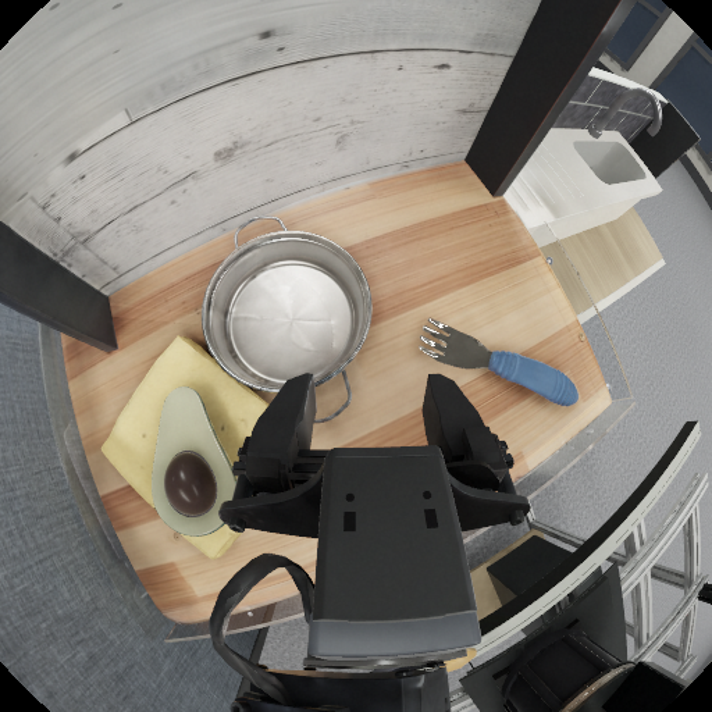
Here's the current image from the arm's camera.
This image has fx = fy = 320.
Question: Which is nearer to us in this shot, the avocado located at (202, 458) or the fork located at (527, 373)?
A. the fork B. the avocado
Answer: B

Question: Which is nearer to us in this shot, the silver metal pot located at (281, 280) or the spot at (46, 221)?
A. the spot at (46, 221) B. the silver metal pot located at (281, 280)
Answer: A

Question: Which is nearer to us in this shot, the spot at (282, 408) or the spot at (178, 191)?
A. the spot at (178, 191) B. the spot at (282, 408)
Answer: B

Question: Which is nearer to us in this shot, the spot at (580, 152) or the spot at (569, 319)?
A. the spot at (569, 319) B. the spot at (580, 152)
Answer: A

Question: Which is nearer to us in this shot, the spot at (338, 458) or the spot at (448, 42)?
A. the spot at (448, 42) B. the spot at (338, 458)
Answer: B

